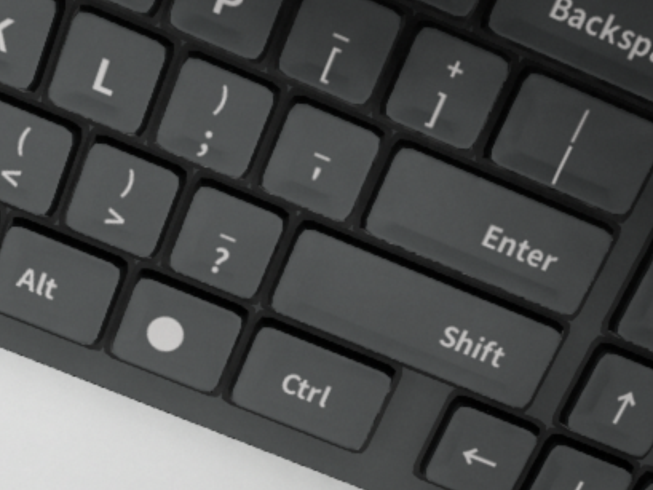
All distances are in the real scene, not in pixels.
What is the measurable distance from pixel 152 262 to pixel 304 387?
3.5 cm

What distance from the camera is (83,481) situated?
0.669 ft

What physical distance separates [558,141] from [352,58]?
3.7 cm

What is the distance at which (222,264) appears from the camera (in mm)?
183

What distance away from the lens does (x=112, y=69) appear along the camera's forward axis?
0.574ft

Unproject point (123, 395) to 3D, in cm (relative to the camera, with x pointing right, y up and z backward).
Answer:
(-3.8, -2.8, -19.4)

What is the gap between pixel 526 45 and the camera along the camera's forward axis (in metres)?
0.172

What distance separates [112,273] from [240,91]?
40 millimetres

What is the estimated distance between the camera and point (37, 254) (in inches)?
7.23

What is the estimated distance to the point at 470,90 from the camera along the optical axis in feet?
0.573

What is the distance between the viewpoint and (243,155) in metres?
0.178

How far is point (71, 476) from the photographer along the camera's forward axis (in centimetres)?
20.4

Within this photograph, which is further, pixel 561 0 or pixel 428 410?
pixel 428 410

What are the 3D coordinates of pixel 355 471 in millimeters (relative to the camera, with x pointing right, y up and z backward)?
(5, -43, -197)

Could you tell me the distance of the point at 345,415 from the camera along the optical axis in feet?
0.625

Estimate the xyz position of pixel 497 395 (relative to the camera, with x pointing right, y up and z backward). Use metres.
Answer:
(0.031, -0.027, -0.189)

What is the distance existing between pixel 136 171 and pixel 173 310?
0.026 m

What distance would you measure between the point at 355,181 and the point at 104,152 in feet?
0.141

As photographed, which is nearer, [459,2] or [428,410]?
[459,2]

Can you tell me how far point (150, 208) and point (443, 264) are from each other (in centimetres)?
5.2
